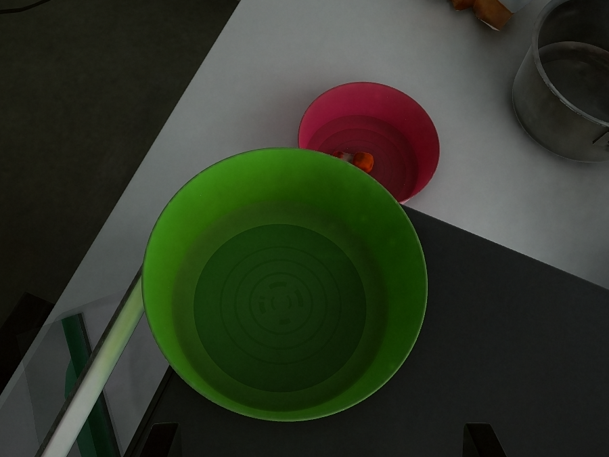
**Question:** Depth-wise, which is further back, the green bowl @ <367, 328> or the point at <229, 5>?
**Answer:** The point at <229, 5>.

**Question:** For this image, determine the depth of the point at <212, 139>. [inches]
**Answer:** Around 22.7 in.

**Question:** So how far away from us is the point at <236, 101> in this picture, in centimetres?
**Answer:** Around 59.4 cm.

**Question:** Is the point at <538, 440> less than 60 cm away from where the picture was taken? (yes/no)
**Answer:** Yes.

